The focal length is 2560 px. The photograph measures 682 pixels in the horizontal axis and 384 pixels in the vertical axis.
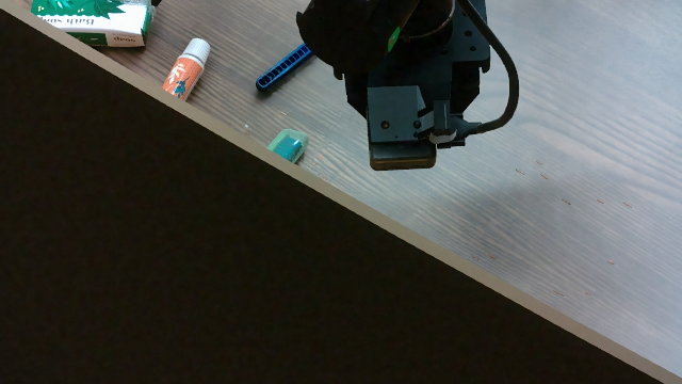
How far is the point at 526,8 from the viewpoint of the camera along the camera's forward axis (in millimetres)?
1949

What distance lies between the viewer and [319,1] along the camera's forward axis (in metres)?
1.53

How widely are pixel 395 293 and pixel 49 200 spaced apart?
0.20 m

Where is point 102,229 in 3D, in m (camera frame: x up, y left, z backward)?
(-0.015, 0.097, -1.046)

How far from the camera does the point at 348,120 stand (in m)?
1.90

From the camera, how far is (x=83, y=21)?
1934 millimetres

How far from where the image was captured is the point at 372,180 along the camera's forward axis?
1864 millimetres

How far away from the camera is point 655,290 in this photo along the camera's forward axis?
179.3 cm

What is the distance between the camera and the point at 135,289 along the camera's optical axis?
3.505ft

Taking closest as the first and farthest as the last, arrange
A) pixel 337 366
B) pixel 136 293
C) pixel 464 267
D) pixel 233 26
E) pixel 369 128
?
1. pixel 464 267
2. pixel 337 366
3. pixel 136 293
4. pixel 369 128
5. pixel 233 26

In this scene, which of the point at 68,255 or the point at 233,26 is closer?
the point at 68,255

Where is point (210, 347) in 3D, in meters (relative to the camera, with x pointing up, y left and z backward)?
(-0.064, 0.054, -1.061)

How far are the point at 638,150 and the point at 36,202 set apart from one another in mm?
866

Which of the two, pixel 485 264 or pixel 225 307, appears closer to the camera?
pixel 225 307

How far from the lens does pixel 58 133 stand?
3.301 ft

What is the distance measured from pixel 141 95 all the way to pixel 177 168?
3.8 centimetres

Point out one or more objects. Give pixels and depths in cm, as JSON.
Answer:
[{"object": "blue razor", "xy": [281, 74], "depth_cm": 191.4}]

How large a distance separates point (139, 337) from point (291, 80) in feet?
2.73
